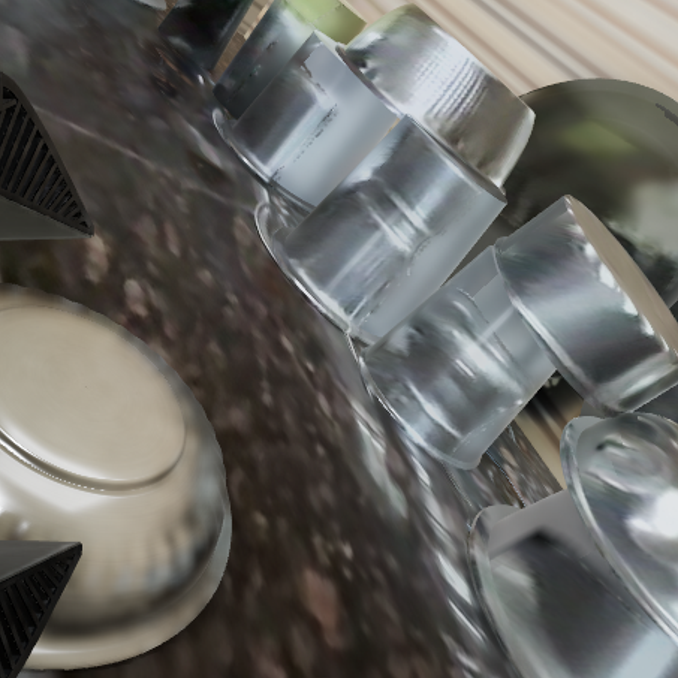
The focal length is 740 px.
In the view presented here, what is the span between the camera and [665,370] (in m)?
0.43

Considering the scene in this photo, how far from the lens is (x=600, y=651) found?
0.38 m

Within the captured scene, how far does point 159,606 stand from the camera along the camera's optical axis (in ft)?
0.84

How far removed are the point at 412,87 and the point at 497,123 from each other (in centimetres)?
7.7

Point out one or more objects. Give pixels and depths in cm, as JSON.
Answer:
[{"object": "round silver metal container", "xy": [573, 306], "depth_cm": 42.4}]

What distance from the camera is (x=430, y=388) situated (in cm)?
49.9

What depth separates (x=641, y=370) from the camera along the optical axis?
42.9cm

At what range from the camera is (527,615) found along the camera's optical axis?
1.322ft

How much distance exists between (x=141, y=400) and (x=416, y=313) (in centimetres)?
27.5

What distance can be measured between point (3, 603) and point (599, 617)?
0.32 m

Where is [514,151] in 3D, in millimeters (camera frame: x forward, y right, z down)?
(631, 153, -163)

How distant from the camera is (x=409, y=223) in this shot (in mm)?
546

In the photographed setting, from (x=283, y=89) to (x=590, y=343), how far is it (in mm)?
420

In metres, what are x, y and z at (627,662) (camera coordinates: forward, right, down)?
(0.374, 0.147, 0.162)

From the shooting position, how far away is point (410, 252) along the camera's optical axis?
0.56 m

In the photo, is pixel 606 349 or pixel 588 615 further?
pixel 606 349
